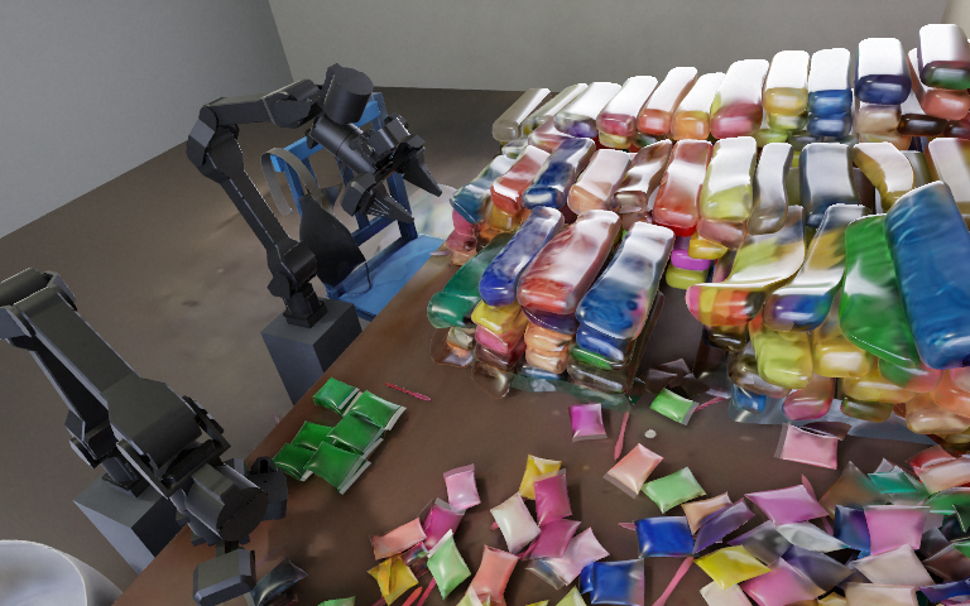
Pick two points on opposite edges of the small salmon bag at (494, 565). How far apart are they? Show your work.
Real size ≈ 5.4 cm
Opposite edges: (485, 591), (501, 550)
Size in the image = sqrt((501 - 485)^2 + (591 - 550)^2) = 44 px
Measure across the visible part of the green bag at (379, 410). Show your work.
Real size ≈ 7.1 cm
Opposite edges: (358, 399), (396, 419)
Size in the image = sqrt((396 - 358)^2 + (419 - 399)^2) = 43 px
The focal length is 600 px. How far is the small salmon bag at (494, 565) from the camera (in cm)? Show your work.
Distance = focal length * real size / size in the image = 600 * 5.4 / 44 = 73.6 cm
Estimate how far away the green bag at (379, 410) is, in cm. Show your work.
Distance = focal length * real size / size in the image = 600 * 7.1 / 43 = 99.1 cm
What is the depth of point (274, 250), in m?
1.139
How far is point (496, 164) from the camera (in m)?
1.357
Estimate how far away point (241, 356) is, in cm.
219.2
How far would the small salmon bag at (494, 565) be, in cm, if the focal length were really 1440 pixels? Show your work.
Distance = focal length * real size / size in the image = 1440 * 5.4 / 44 = 176.7 cm
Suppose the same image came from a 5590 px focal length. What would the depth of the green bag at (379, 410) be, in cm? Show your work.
Distance = focal length * real size / size in the image = 5590 * 7.1 / 43 = 923.0 cm
